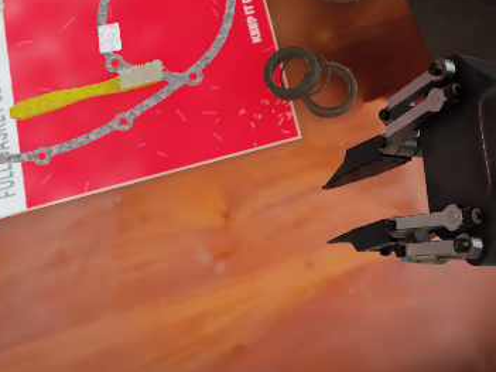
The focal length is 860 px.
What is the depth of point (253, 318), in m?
0.583
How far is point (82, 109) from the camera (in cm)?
64.5
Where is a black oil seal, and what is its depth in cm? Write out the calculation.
Position in the image: (290, 51)
Endpoints: (266, 86), (316, 61)
Apparent span = √((316 - 266)² + (86 - 61)²) = 56 px
True span ≈ 4.0 cm
Distance from the camera = focal length · true span / apparent span = 860 · 4.0 / 56 = 61.4 cm
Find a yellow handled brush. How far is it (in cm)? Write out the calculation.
Position in the image: (37, 103)
Endpoints: (10, 112), (162, 69)
Apparent span = √((162 - 10)² + (112 - 69)²) = 158 px
True span ≈ 11.9 cm
Distance from the camera = focal length · true span / apparent span = 860 · 11.9 / 158 = 64.8 cm
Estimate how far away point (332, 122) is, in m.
0.627
